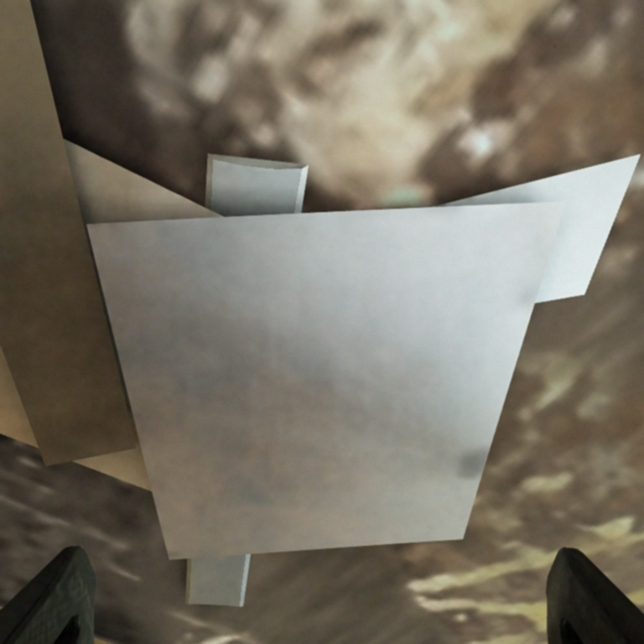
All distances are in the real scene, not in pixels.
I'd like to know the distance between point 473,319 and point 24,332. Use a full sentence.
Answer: A string stretched from point 473,319 to point 24,332 would measure 86 mm.
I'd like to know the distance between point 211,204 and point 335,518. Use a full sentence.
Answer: A string stretched from point 211,204 to point 335,518 would measure 85 mm.
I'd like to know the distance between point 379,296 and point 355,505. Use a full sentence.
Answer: A string stretched from point 379,296 to point 355,505 would measure 62 mm.
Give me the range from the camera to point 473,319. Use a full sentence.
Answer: The distance between the lens and point 473,319 is 99 mm.
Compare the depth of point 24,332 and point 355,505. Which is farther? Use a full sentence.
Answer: Seen from the camera, of point 24,332 and point 355,505 the further one is point 355,505.
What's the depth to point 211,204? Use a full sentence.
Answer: Point 211,204 has a depth from the camera of 91 mm.
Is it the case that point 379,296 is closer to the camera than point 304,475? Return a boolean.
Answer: True
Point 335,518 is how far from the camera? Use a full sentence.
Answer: From the viewpoint of this photo, point 335,518 is 132 mm away.
